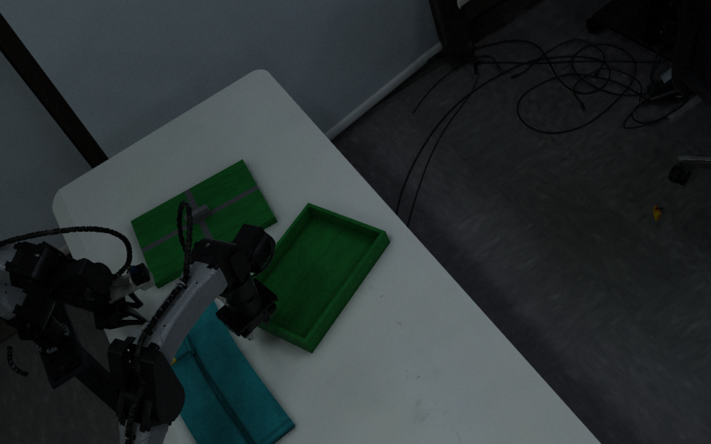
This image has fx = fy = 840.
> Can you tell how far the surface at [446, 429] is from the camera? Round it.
Roughly 1.4 m from the viewpoint.
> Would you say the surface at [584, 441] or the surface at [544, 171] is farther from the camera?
The surface at [544, 171] is the farther one.
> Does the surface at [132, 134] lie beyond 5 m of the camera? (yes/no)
No.
